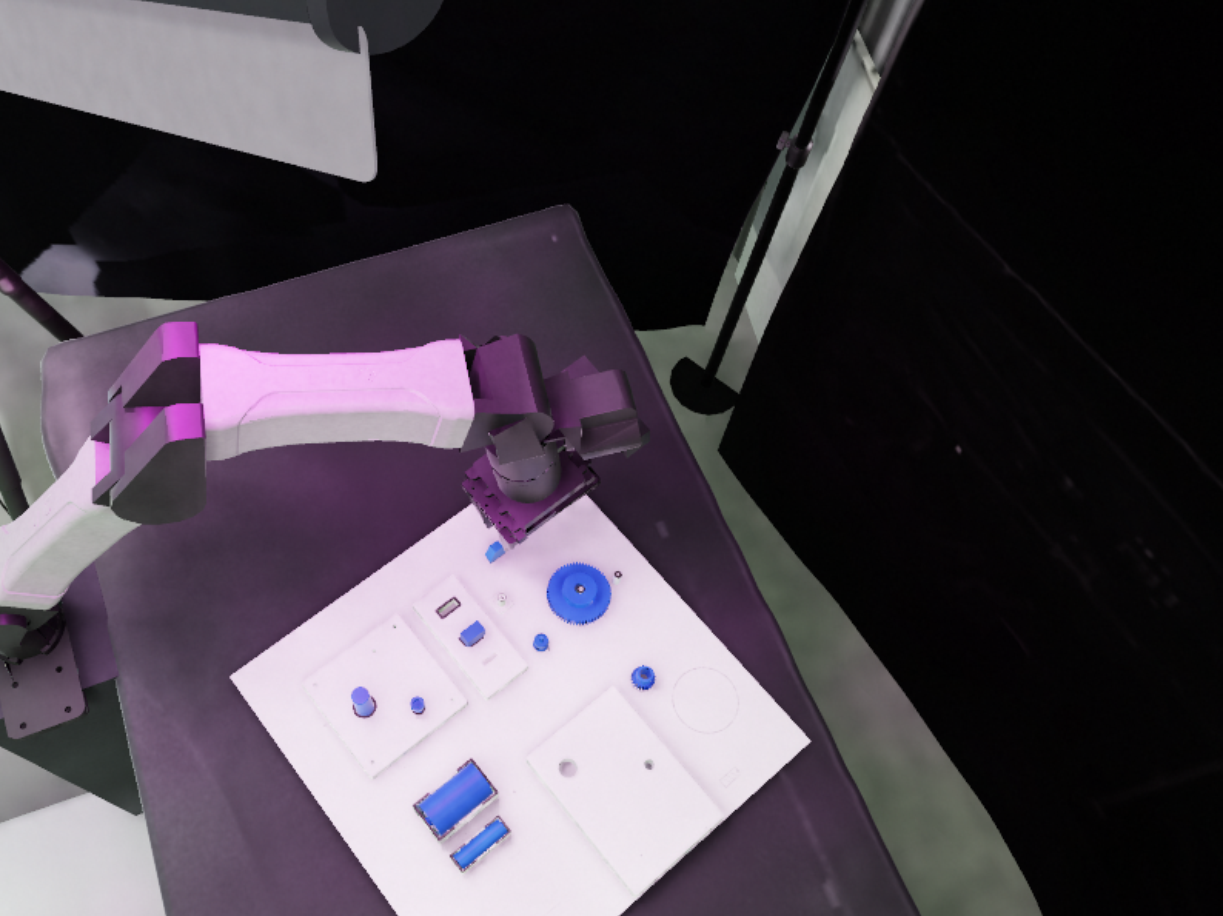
Edge to edge, the large blue gear spans 6cm.
